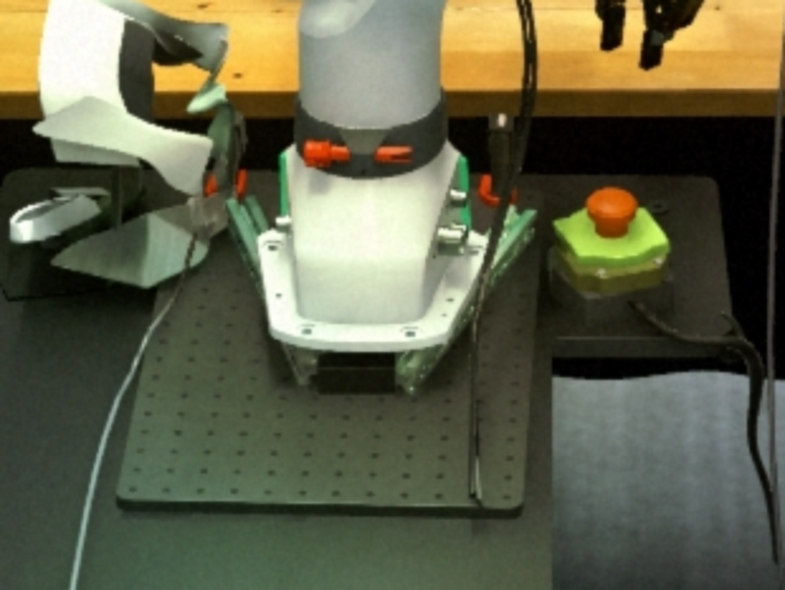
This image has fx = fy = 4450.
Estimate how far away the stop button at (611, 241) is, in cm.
353.4
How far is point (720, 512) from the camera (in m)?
4.758
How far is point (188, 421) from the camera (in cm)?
340.4
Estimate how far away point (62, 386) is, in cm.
347.5
